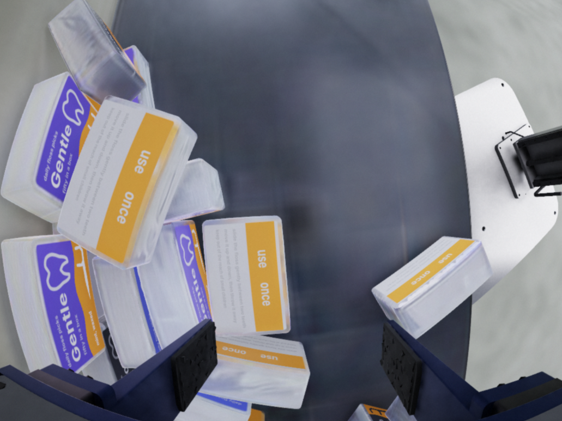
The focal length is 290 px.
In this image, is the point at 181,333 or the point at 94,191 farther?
the point at 181,333

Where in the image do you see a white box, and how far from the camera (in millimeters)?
(237, 257), 202 millimeters

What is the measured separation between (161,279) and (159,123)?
9.7 cm

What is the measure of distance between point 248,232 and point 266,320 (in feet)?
0.21

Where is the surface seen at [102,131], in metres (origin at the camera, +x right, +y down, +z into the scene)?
(-0.103, -0.044, 0.143)

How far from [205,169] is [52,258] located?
0.11 meters

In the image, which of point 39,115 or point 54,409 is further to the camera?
point 39,115

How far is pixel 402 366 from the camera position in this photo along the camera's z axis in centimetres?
10.2

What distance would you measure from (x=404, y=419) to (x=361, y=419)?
0.07 meters

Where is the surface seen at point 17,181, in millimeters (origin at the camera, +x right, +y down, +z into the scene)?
(-150, -15, 119)

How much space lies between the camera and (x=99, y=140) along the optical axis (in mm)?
143

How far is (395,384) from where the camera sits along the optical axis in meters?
0.11

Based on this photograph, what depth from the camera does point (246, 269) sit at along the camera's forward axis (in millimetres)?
201

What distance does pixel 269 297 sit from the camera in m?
0.20

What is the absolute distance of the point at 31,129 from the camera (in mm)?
130

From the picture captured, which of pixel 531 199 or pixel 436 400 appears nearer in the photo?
pixel 436 400

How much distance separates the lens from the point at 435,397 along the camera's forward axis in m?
0.07

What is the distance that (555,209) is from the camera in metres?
0.65
